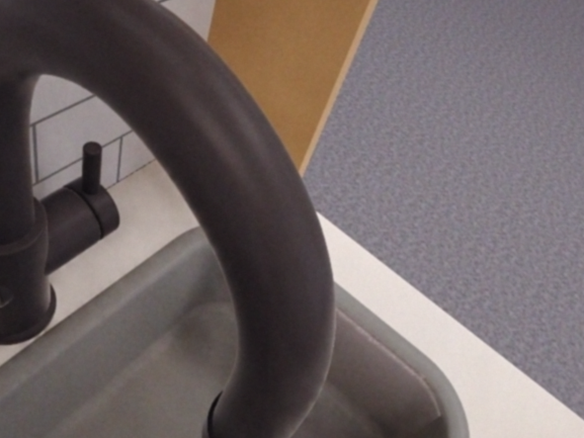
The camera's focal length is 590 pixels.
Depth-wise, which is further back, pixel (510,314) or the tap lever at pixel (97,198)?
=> pixel (510,314)
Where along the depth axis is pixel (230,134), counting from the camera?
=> about 11.2 cm
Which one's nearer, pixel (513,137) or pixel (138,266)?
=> pixel (138,266)
